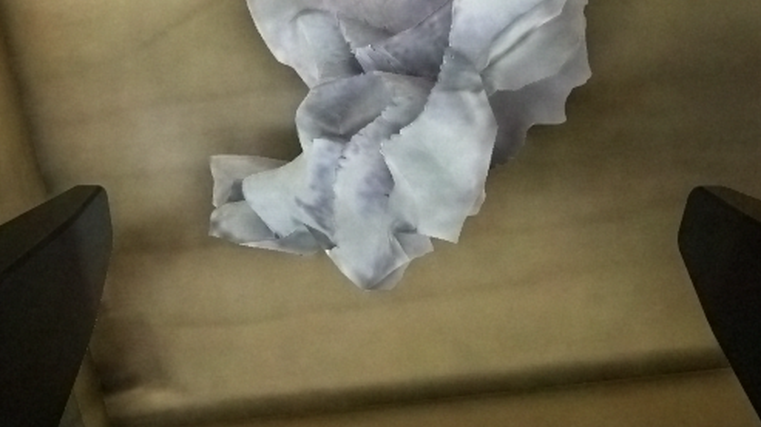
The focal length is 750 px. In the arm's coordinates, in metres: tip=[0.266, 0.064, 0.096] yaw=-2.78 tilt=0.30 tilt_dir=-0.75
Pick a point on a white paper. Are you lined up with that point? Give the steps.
White paper: at (419, 67)
Where the gripper would land: (397, 200)
Gap right in the image ~ 0.002 m
Gap up in the image ~ 0.020 m
Image right, in the arm's axes = (cos(yaw), sin(yaw)) = (cos(-2.78), sin(-2.78)) = (-0.935, -0.354)
Image up, in the arm's axes = (-sin(yaw), cos(yaw)) = (0.354, -0.935)
Move = gap right * image right + gap up * image up = 0.002 * (-0.935, -0.354) + 0.020 * (0.354, -0.935) = (0.005, -0.019) m
Goal = tip + move = (0.266, 0.064) + (0.005, -0.019) = (0.271, 0.045) m
Length of the move = sqrt(0.005**2 + (-0.019)**2) = 0.01965 m
Lined up (within 0.02 m)? 0.01965 < 0.02, so yes
